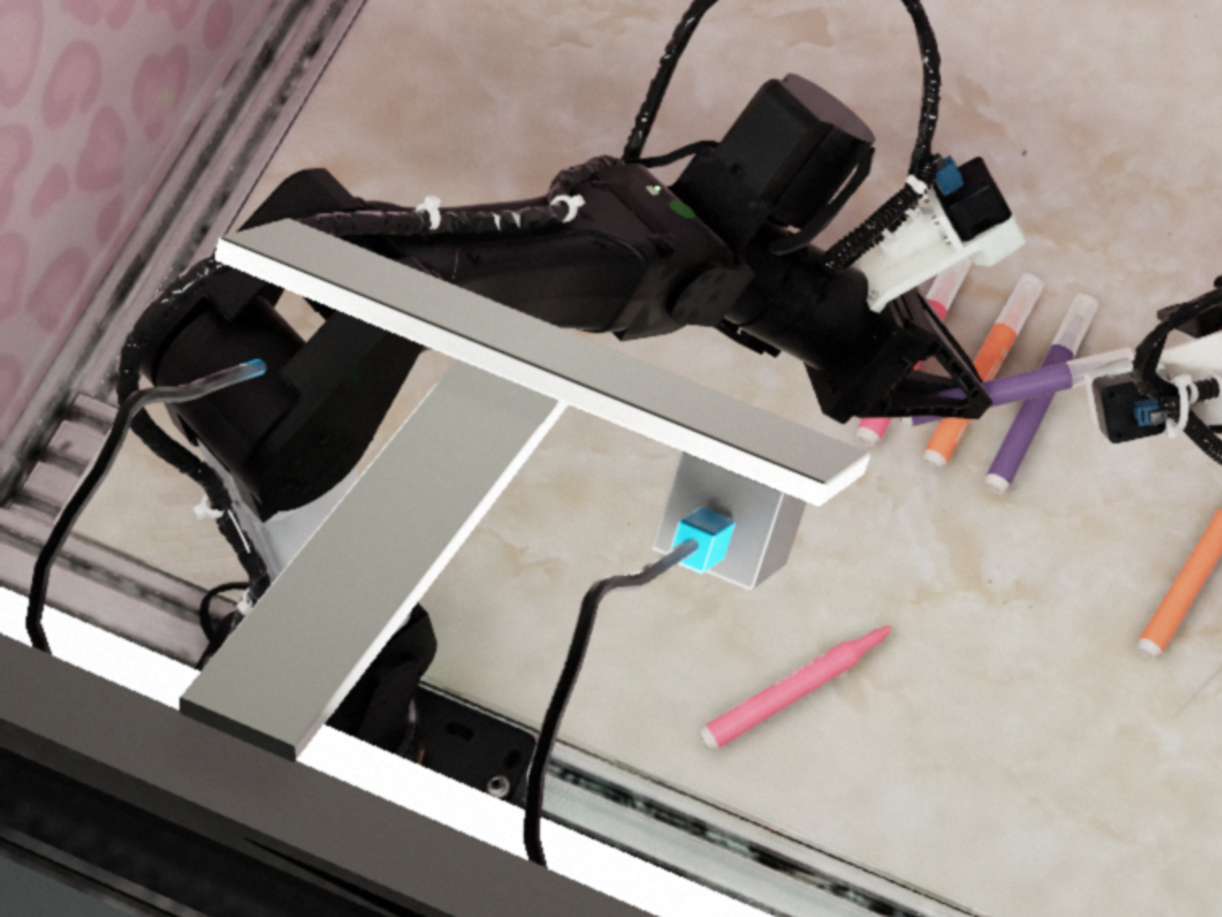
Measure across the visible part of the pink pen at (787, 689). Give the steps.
Real size ≈ 12.6 cm
Opposite edges: (703, 741), (892, 626)
Size in the image = √((892 − 703)² + (741 − 626)²) = 221 px
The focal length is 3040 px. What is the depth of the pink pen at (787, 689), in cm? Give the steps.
Distance from the camera = focal length × real size / size in the image = 3040 × 12.6 / 221 = 173.3 cm
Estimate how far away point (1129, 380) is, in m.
1.564
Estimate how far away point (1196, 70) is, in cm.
187.0
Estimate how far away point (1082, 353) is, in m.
1.794
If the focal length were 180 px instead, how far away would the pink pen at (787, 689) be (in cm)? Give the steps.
Distance from the camera = focal length × real size / size in the image = 180 × 12.6 / 221 = 10.3 cm
